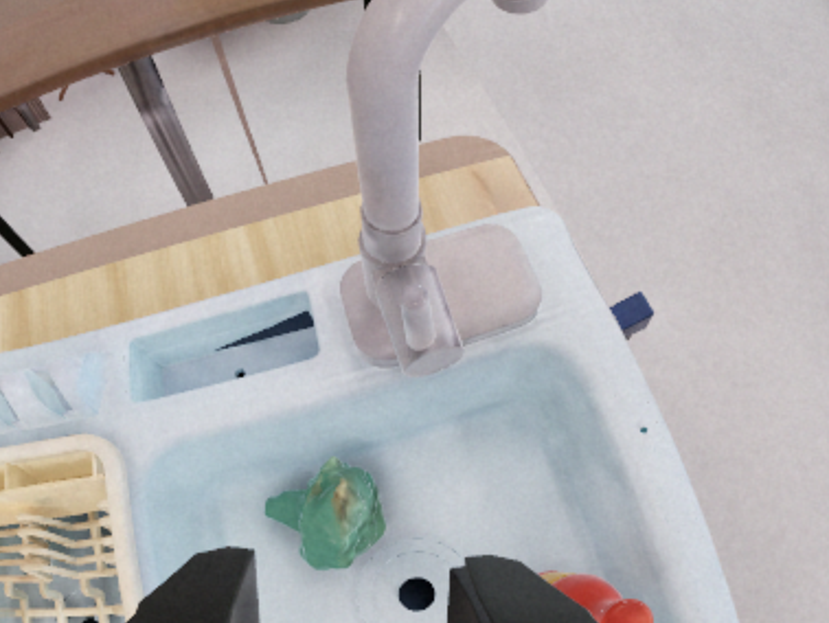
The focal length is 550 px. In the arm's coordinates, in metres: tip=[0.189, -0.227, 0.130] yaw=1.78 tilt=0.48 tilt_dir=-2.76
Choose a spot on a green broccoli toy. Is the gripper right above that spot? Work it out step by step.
Green broccoli toy: at (347, 496)
Where the gripper would land: (389, 577)
Gap right in the picture ≈ -0.017 m
Gap up in the picture ≈ 0.037 m
Picture right, in the arm's axes = (cos(yaw), sin(yaw)) = (cos(1.78), sin(1.78)) = (-0.208, 0.978)
Picture up, in the arm's axes = (-sin(yaw), cos(yaw)) = (-0.978, -0.208)
Move = gap right · picture right + gap up · picture up = -0.017 · (-0.208, 0.978) + 0.037 · (-0.978, -0.208) = (-0.033, -0.024) m
New position = tip + move = (0.189, -0.227) + (-0.033, -0.024) = (0.156, -0.251) m
Distance to move = √((-0.033)² + (-0.024)²) = 0.041 m
Lined up (within 0.02 m)? 0.041 ≥ 0.02, so no
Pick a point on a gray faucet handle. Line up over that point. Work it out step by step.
Gray faucet handle: at (413, 332)
Where the gripper would land: (389, 577)
Gap right in the picture ≈ 0.013 m
Gap up in the picture ≈ 0.081 m
Picture right, in the arm's axes = (cos(yaw), sin(yaw)) = (cos(1.78), sin(1.78)) = (-0.208, 0.978)
Picture up, in the arm's axes = (-sin(yaw), cos(yaw)) = (-0.978, -0.208)
Move = gap right · picture right + gap up · picture up = 0.013 · (-0.208, 0.978) + 0.081 · (-0.978, -0.208) = (-0.082, -0.004) m
New position = tip + move = (0.189, -0.227) + (-0.082, -0.004) = (0.107, -0.231) m
Distance to move = √((-0.082)² + (-0.004)²) = 0.082 m
Lined up to begin with (within 0.02 m)? 0.082 ≥ 0.02, so no
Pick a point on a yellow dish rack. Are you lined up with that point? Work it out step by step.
Yellow dish rack: at (18, 483)
Where the gripper would land: (389, 577)
Gap right in the picture ≈ -0.180 m
Gap up in the picture ≈ 0.028 m
Picture right, in the arm's axes = (cos(yaw), sin(yaw)) = (cos(1.78), sin(1.78)) = (-0.208, 0.978)
Picture up, in the arm's axes = (-sin(yaw), cos(yaw)) = (-0.978, -0.208)
Move = gap right · picture right + gap up · picture up = -0.180 · (-0.208, 0.978) + 0.028 · (-0.978, -0.208) = (0.010, -0.182) m
New position = tip + move = (0.189, -0.227) + (0.010, -0.182) = (0.199, -0.409) m
Distance to move = √(0.010² + (-0.182)²) = 0.182 m
Lined up (within 0.02 m)? 0.182 ≥ 0.02, so no
